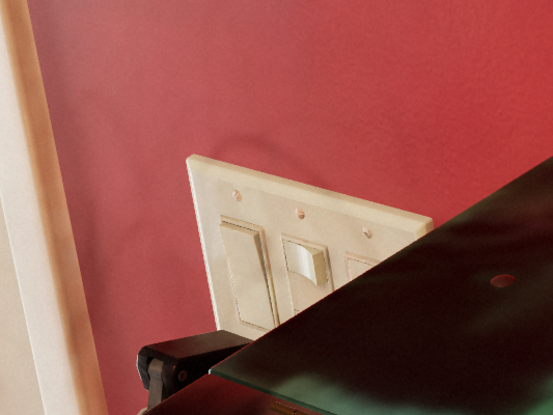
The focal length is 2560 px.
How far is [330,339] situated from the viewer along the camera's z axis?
1007 millimetres

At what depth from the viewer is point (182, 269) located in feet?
4.648

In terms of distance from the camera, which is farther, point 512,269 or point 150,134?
point 150,134

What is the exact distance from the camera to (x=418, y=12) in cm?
120.3

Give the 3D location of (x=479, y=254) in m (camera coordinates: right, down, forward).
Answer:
(0.084, 0.020, 1.055)

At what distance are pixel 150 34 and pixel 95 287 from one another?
0.637 feet

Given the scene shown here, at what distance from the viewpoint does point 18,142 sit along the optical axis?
56.92 inches

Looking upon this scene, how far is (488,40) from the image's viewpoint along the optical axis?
117.9 centimetres

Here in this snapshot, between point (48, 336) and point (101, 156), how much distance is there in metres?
0.136

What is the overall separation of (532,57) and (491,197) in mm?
91

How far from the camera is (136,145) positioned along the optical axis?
1400mm

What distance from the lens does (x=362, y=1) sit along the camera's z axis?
4.026 feet

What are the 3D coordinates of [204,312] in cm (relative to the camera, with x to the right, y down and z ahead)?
(-4.0, 5.8, 141.8)

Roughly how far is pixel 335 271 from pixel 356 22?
14.4cm

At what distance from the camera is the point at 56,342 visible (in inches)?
59.10

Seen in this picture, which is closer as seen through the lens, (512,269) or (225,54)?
(512,269)

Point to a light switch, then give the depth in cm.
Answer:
[251, 277], 136.0 cm

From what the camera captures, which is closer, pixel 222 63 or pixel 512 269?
pixel 512 269
